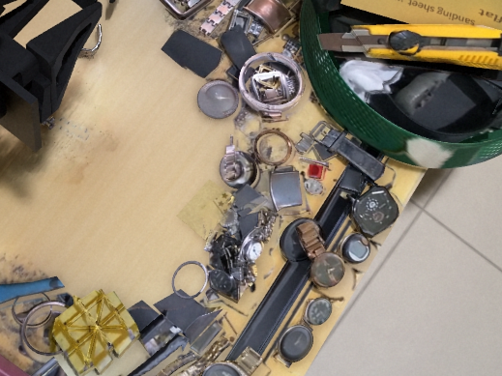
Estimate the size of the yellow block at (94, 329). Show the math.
Actual size ≈ 6.0 cm
Opposite edges: (63, 350), (125, 309)
Size in the image = √((125 − 63)² + (350 − 309)²) = 74 px
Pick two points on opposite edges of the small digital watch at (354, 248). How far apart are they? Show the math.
Actual size ≈ 2.8 cm
Opposite edges: (344, 238), (365, 259)
Size in the image = √((365 − 344)² + (259 − 238)²) = 30 px
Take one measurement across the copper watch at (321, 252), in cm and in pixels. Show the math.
Actual size ≈ 6.3 cm
Opposite edges: (313, 223), (332, 287)
Size in the image = √((332 − 313)² + (287 − 223)²) = 67 px
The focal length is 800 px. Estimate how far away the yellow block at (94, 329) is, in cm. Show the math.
Depth = focal length × actual size ÷ size in the image = 800 × 6.0 ÷ 74 = 64.9 cm
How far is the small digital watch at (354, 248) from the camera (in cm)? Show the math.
Depth = focal length × actual size ÷ size in the image = 800 × 2.8 ÷ 30 = 74.7 cm
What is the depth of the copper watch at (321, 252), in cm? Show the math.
Depth = focal length × actual size ÷ size in the image = 800 × 6.3 ÷ 67 = 75.2 cm
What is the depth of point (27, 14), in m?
0.561
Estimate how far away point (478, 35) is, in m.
0.752
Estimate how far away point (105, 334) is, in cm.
67.1
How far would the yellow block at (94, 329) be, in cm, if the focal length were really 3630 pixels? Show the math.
Depth = focal length × actual size ÷ size in the image = 3630 × 6.0 ÷ 74 = 294.3 cm
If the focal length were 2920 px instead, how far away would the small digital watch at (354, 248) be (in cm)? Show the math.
Depth = focal length × actual size ÷ size in the image = 2920 × 2.8 ÷ 30 = 272.5 cm
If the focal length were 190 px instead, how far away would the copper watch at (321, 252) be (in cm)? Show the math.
Depth = focal length × actual size ÷ size in the image = 190 × 6.3 ÷ 67 = 17.9 cm
